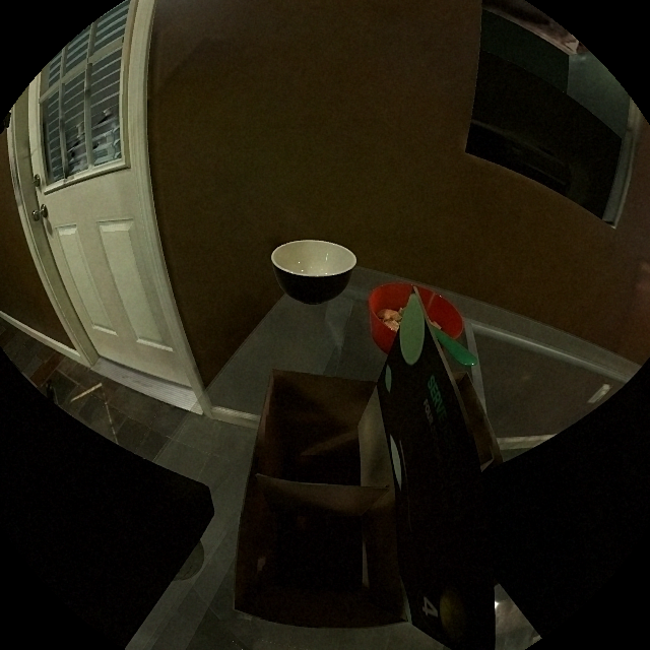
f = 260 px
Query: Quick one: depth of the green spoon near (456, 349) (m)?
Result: 0.231 m.
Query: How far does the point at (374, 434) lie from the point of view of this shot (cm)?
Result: 12.1 cm.
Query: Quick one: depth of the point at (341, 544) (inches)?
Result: 5.6 in.
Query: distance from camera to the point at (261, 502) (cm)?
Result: 10.3 cm.
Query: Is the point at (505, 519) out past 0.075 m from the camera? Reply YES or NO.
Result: NO.
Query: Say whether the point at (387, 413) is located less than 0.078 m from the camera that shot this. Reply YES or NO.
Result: NO.
